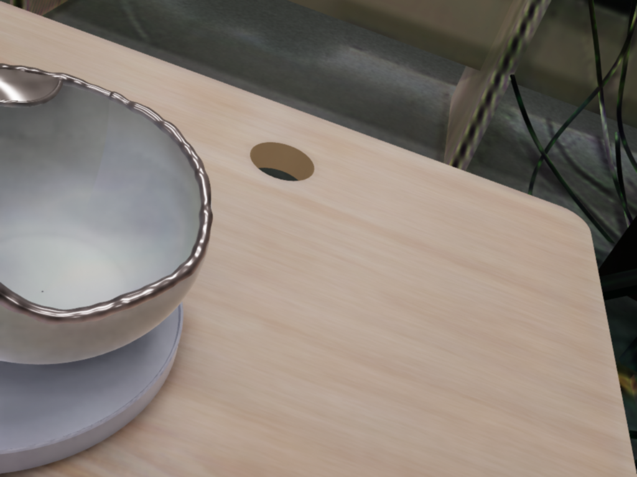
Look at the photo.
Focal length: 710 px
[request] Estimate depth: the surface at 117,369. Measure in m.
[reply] 0.325 metres
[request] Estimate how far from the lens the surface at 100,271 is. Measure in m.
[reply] 0.356 metres
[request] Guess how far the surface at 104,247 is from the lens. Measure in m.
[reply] 0.364 metres
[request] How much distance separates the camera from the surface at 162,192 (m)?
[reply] 0.360 metres
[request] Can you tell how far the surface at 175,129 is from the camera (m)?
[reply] 0.335 metres
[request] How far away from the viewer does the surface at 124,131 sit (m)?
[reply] 0.353 metres
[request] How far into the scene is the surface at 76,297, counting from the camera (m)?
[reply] 0.341 metres
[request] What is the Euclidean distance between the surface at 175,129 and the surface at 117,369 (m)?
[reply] 0.114 metres
